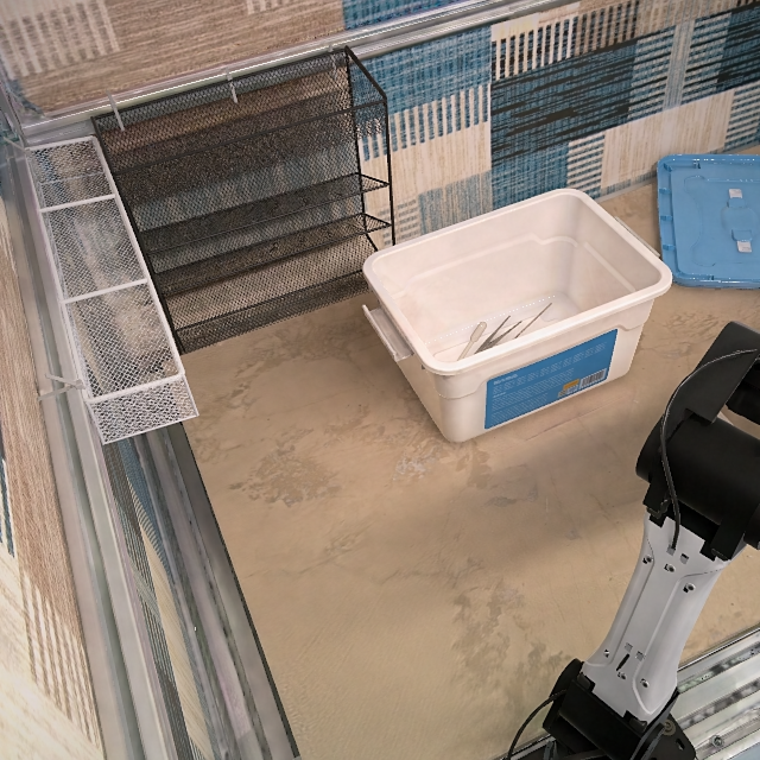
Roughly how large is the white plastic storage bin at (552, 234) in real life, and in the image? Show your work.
True size: about 35.1 cm
Edges: (393, 357), (655, 250)
Apparent size = sqrt((655 - 393)^2 + (357 - 250)^2) = 283 px
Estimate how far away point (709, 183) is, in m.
1.361
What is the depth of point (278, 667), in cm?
86.8
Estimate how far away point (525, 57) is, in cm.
117.9
